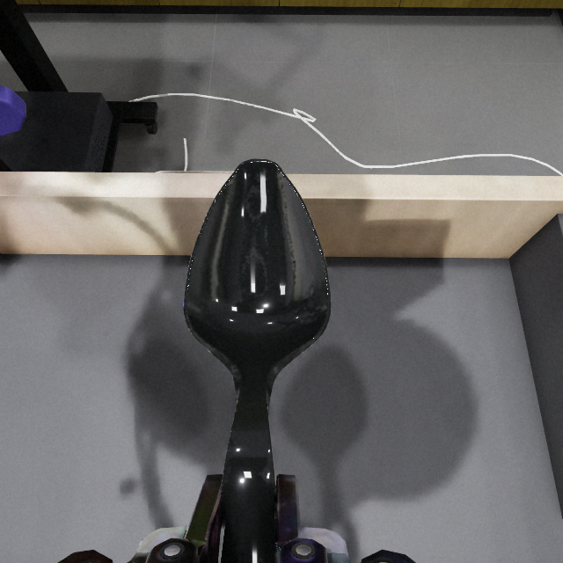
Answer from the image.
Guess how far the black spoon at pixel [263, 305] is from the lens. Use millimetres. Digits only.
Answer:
185
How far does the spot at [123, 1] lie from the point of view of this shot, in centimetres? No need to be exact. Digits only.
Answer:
149
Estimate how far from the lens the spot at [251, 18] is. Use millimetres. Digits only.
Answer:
1597
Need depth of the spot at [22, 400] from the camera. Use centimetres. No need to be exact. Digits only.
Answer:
32
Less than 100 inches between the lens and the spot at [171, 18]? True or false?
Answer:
True
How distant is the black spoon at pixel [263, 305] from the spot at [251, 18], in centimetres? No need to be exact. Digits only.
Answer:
171
